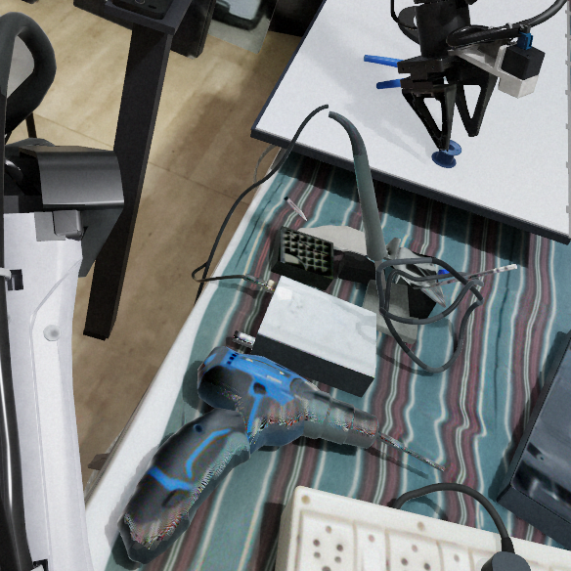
Query: From the camera's point of view, how much farther is the blue black cordless drill at (x=273, y=394) than the spot at pixel (x=5, y=358) (centimeters)? Leave out the unit.
Result: 41.9
Query: From the camera's point of view, how much farther is the spot at pixel (x=170, y=18) than the white-topped box at (x=305, y=344) (centimeters)? Leave out the unit.
Result: 33.3
Query: From the camera's point of view, how much farther is the spot at pixel (x=540, y=11) than the spot at pixel (x=30, y=361) (centimeters)? Leave out the unit.
Result: 101.7
Query: What is the distance between the camera and the coiled dark grey cable at (x=385, y=316) (centimeters)? Leave out the unit.
Result: 74.5
Query: what depth is the spot at pixel (x=531, y=79) at
Give it in centimeters. Leave out the unit.
Result: 81.4
Query: Given 170 centimeters, is the spot at pixel (x=326, y=101) nearer the camera than that? True or false?
Result: true
Query: Estimate the distance between the camera and the spot at pixel (x=355, y=155). Give it in centimeters. Leave out the unit.
Result: 73.7
